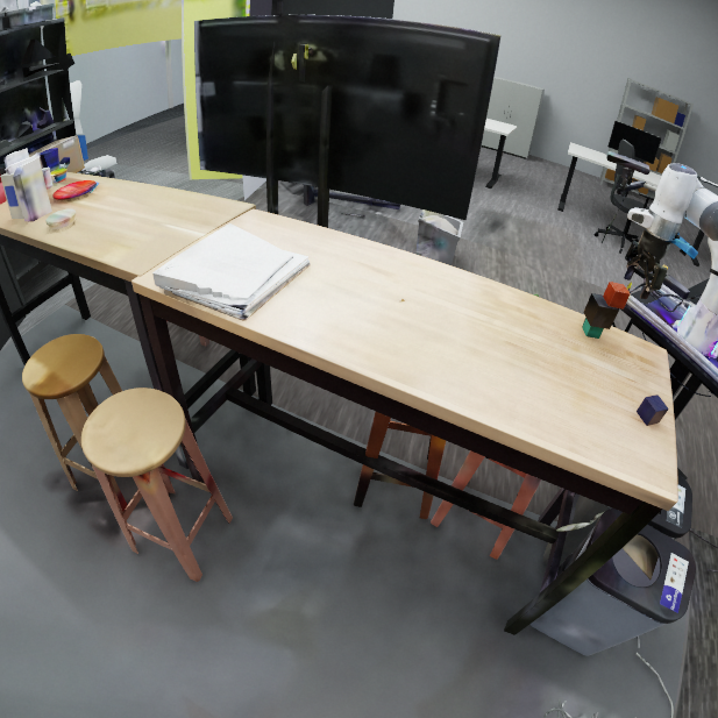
> between point (471, 356) and point (371, 171) which is further from camera
Point (371, 171).
> What's the depth to point (504, 658)? Give it in cm.
About 137.1 cm.
> i need the depth for the black cube @ (595, 315)
Give it in cm.
About 112.2 cm.
> Camera-to-point (528, 350) range? Give it in cm.
About 110.7 cm.
